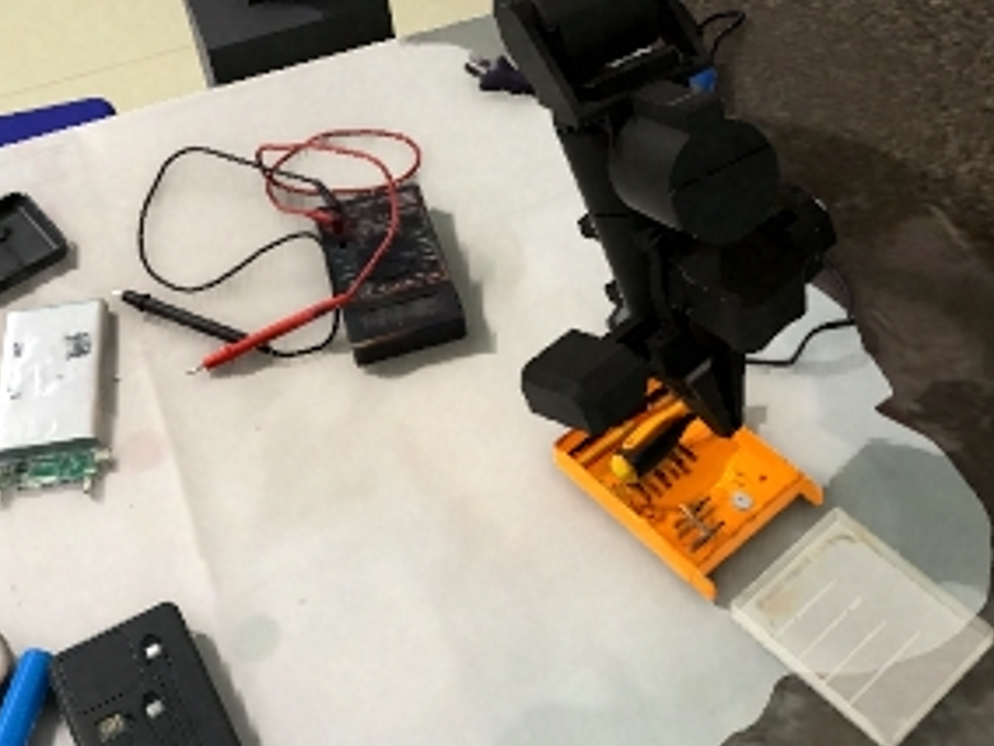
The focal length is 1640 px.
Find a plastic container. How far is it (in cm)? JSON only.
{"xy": [852, 593], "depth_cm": 87.3}
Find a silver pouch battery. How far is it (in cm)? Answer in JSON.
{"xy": [40, 383], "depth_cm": 96.9}
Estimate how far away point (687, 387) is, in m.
0.868
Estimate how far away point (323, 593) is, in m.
0.879
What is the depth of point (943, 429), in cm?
95.3
